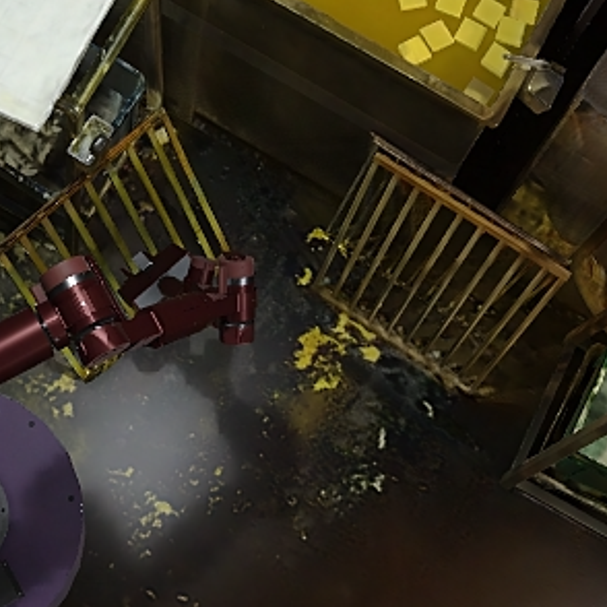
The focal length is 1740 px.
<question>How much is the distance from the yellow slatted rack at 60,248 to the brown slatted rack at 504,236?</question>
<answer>0.92 m</answer>
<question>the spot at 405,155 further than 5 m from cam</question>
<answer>no</answer>
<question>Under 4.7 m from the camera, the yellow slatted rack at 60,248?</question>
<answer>yes</answer>
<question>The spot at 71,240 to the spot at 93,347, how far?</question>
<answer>1.12 m</answer>
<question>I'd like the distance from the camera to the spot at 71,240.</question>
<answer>3.92 m</answer>
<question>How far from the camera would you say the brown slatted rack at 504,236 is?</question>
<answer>3.58 m</answer>
